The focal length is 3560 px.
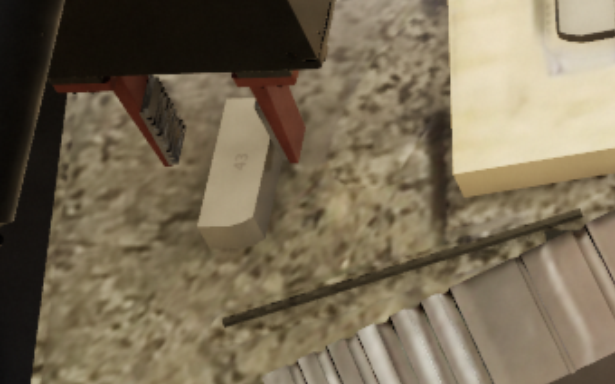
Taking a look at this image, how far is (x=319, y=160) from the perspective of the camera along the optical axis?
1.555m

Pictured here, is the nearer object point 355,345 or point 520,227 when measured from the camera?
point 355,345

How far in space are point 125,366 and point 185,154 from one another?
4.30 inches

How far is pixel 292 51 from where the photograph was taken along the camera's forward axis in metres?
1.429

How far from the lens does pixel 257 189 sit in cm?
153.2

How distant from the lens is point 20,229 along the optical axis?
2422 mm

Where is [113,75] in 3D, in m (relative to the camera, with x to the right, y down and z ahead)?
(-0.080, -0.048, 1.466)

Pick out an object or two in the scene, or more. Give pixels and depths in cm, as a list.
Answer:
- off-white block (234, 198): 153.3 cm
- thin dark rod (342, 285): 150.7 cm

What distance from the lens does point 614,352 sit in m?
1.342

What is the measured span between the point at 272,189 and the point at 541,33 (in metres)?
0.135

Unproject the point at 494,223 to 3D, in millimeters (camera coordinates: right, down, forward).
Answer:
(79, 13, 1508)

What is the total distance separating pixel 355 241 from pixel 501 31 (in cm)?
11.2

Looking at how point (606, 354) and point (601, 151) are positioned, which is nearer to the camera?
point (606, 354)

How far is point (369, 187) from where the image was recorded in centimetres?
153.8

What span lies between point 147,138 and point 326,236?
8.8 centimetres

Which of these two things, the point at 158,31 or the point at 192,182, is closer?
the point at 158,31

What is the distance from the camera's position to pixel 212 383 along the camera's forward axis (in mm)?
1504

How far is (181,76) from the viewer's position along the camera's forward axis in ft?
5.264
